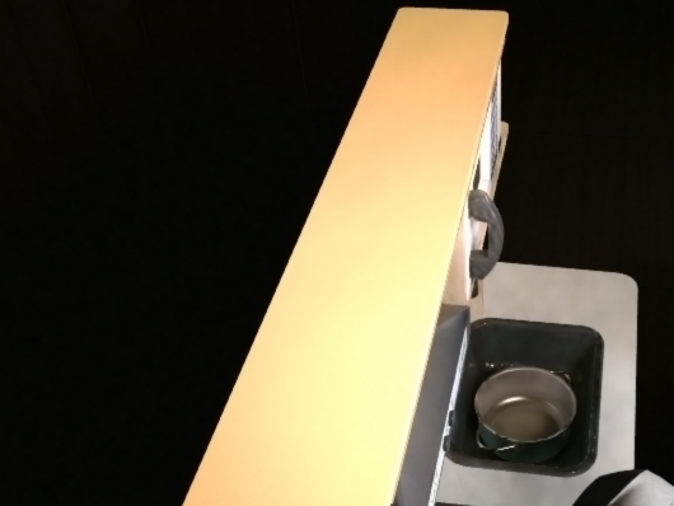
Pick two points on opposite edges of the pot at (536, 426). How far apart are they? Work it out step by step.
Real size ≈ 11.5 cm
Edges: (477, 415), (574, 415)
Size in pixels = 574 − 477 = 97 px
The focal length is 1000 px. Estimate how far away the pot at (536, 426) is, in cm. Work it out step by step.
Depth = focal length × real size / size in pixels = 1000 × 11.5 / 97 = 118.6 cm
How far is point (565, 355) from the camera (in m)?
1.288
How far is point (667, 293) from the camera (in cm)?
215.7
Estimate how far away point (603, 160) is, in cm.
255.0
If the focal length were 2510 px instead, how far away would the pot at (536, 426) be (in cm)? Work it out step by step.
Depth = focal length × real size / size in pixels = 2510 × 11.5 / 97 = 297.6 cm
